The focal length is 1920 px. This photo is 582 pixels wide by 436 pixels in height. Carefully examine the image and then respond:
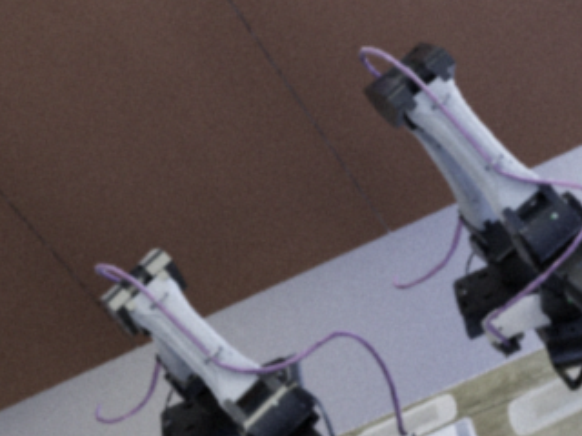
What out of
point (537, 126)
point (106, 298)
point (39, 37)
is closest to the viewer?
point (106, 298)

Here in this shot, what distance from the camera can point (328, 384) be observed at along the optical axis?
12.293 feet

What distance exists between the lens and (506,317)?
2.348 metres

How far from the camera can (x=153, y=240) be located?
3894mm

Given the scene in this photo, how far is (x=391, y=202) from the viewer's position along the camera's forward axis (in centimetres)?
389.2

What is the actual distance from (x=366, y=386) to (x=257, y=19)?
73.5 centimetres

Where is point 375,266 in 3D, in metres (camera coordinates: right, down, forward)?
(0.172, 0.098, 3.903)

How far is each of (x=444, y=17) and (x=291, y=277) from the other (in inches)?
27.69

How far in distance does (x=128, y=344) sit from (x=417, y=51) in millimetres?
1900

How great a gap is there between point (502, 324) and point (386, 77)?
1.100 feet

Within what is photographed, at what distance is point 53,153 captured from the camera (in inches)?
146.41

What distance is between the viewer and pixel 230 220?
152.73 inches

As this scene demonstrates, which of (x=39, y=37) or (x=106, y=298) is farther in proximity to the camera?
(x=39, y=37)

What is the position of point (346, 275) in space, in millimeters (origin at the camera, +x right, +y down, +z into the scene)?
(113, 117, 3927)

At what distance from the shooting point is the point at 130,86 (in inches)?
142.93

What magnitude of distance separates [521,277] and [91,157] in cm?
140.0

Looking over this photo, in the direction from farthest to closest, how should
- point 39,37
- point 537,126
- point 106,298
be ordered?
1. point 537,126
2. point 39,37
3. point 106,298

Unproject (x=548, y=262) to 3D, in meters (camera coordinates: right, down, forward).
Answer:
(0.302, 0.052, 2.241)

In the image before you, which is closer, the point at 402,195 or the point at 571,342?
the point at 571,342

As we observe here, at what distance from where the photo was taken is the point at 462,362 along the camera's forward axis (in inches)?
142.21

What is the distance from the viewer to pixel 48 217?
382.4 centimetres

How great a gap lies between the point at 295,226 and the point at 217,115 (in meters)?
0.335
